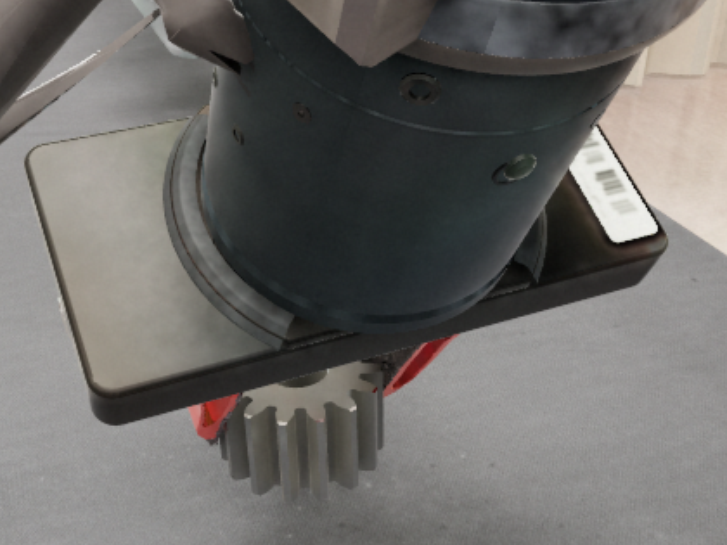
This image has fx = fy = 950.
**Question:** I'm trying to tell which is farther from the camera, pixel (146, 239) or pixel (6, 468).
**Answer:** Pixel (6, 468).

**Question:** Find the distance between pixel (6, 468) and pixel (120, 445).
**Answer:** About 3.8 cm.

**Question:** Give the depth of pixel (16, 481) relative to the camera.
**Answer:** About 30.7 cm.

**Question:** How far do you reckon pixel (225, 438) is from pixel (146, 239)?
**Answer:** About 8.6 cm.

